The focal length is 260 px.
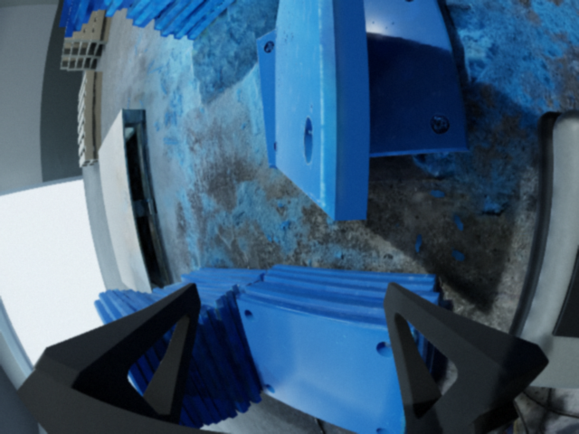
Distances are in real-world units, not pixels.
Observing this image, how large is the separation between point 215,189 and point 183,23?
713 millimetres

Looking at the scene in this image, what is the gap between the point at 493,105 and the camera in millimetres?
363

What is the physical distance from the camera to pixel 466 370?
50 mm

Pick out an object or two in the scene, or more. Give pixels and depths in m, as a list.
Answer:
- blue plastic plate (331,80): 0.142 m
- pallet (135,259): 1.540 m

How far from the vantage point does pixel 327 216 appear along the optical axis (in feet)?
2.281

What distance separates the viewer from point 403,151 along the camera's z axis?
45.0 cm

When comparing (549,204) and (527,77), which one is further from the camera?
(527,77)

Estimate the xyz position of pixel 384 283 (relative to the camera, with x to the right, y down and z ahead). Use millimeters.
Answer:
(214, 149, 539)

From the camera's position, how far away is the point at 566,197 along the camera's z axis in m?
0.205

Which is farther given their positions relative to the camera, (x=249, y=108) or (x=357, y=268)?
(x=249, y=108)

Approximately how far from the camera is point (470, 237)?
466mm

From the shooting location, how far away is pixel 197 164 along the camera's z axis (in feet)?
3.518

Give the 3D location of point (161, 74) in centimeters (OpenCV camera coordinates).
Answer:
(-73.8, -82.1, 120.2)

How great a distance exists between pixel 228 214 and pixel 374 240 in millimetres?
584

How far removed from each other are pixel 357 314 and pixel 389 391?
0.191 m

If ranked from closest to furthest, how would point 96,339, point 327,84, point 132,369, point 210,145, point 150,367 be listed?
1. point 96,339
2. point 327,84
3. point 132,369
4. point 150,367
5. point 210,145

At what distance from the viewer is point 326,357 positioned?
52.1 cm

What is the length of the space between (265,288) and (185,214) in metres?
0.734
